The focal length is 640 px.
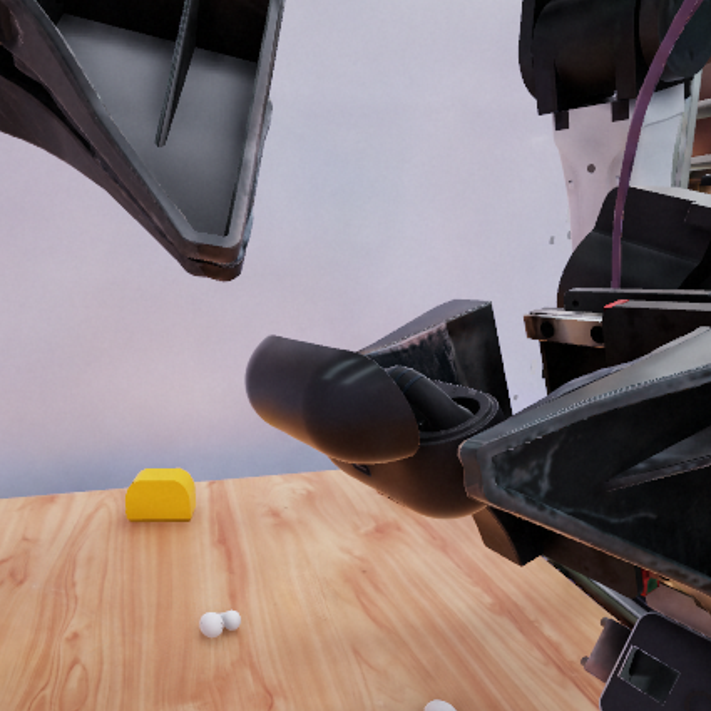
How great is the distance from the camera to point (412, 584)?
48.7 cm

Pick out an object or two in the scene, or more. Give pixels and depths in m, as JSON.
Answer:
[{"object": "white wireless earbud", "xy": [437, 710], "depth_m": 0.336}, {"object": "yellow toy brick", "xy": [163, 502], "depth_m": 0.573}, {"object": "black charging case", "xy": [343, 383], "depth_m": 0.120}]

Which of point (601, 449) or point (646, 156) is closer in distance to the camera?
point (601, 449)

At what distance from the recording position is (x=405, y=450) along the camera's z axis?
0.12 meters

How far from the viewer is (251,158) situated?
14.7 cm

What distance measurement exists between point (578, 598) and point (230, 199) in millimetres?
440

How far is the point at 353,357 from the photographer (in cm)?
12.3

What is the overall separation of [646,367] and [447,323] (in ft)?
0.26

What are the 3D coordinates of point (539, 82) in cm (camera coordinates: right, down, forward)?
(11.5, -17.2, 42.7)

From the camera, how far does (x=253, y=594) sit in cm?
46.4

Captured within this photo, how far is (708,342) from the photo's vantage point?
14.1 cm

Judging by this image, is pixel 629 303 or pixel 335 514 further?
pixel 335 514

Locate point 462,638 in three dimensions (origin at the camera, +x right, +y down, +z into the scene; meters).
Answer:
(0.070, 0.189, 0.423)

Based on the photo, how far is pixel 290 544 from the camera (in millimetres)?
544

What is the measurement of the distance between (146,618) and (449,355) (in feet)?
1.11

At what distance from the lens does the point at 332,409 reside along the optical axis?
0.12 m

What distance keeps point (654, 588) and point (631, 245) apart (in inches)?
5.41

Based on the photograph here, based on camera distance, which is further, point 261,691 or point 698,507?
point 261,691
